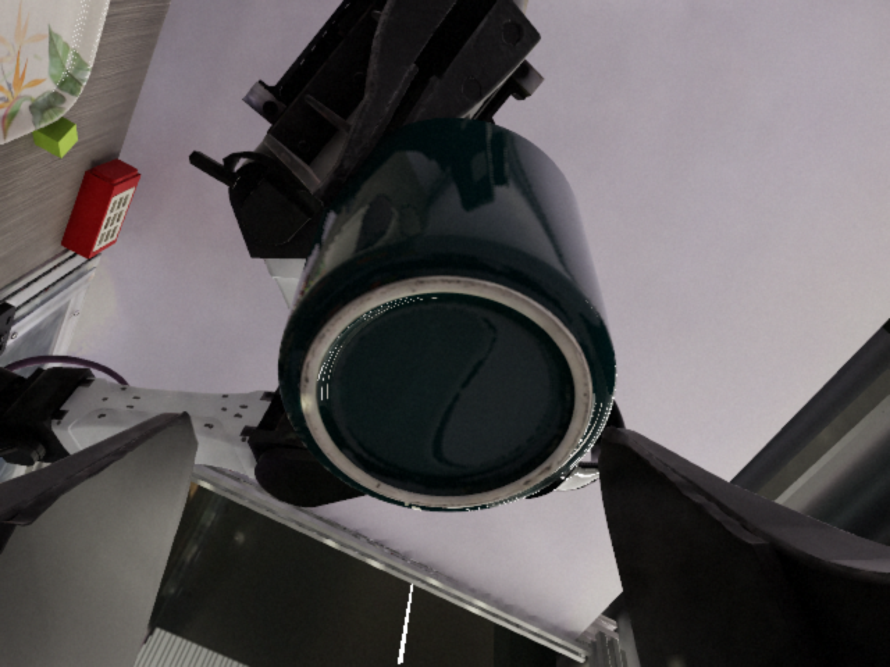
> Depth to the dark green mug, please. I need it in cm. Tell me briefly.
Estimated at 16.0 centimetres.
> Determine how far the end effector tips are from the surface at (356, 75). I need it in cm. Tell me briefly.
Something like 16.2 centimetres.
> Can you confirm the jaws are lined up with the surface at (451, 481) to within 3 centimetres? (yes/no)
No.
